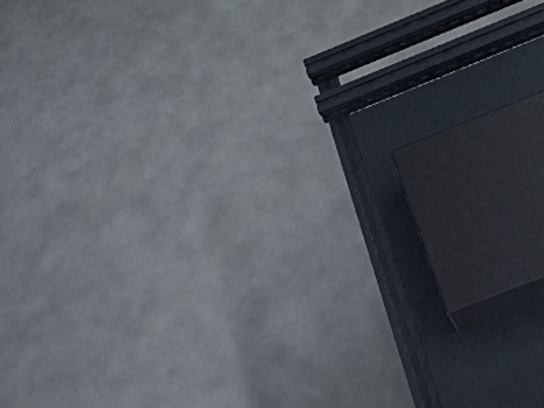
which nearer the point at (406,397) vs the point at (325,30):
the point at (406,397)
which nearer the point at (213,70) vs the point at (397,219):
the point at (397,219)
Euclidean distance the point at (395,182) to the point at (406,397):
717 millimeters
